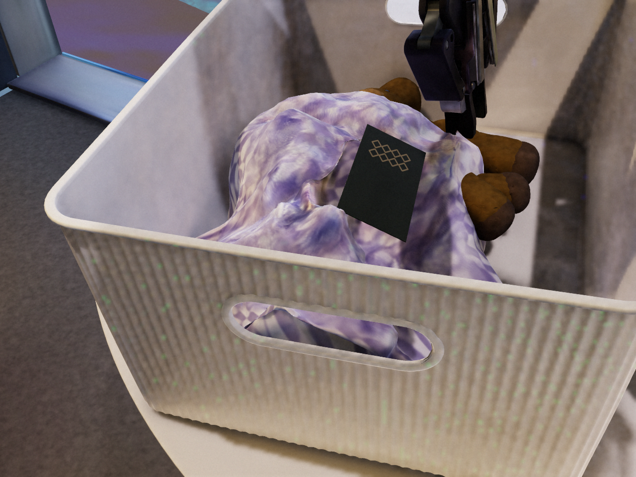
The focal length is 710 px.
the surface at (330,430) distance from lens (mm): 400
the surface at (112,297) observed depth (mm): 368
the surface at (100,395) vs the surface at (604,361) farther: surface at (100,395)
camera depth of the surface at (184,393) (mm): 417
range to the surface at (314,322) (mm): 355
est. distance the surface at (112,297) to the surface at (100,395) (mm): 1086
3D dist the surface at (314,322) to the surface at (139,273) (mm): 89
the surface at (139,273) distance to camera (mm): 346
